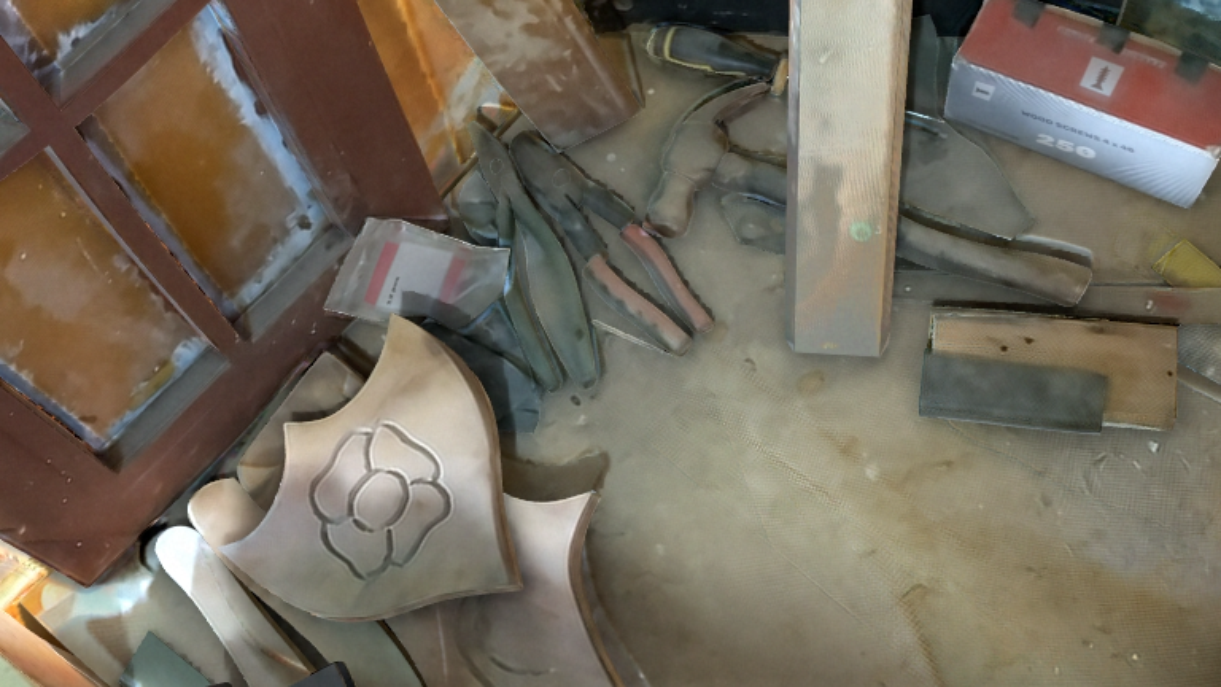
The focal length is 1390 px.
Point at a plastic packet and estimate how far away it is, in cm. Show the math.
Location: (458, 272)
Edges: (345, 260), (498, 297)
Size in the image = √((498 − 345)² + (297 − 260)²) = 157 px
True size ≈ 11.2 cm
Distance from the camera = focal length × true size ÷ size in the image = 1390 × 11.2 ÷ 157 = 99.2 cm
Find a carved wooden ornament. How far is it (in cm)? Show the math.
Location: (426, 477)
Edges: (304, 610), (494, 412)
Size in the image = √((494 − 304)² + (610 − 412)²) = 274 px
True size ≈ 17.0 cm
Distance from the camera = focal length × true size ÷ size in the image = 1390 × 17.0 ÷ 274 = 86.2 cm
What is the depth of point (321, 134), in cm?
84.6
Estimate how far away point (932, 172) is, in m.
0.989
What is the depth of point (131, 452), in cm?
86.8
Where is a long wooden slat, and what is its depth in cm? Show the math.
Location: (825, 139)
Edges: (787, 173), (899, 179)
Size in the image = √((899 − 787)² + (179 − 173)²) = 112 px
True size ≈ 7.0 cm
Distance from the camera = focal length × true size ÷ size in the image = 1390 × 7.0 ÷ 112 = 86.9 cm
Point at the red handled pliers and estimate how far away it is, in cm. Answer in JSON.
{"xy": [541, 163], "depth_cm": 101.6}
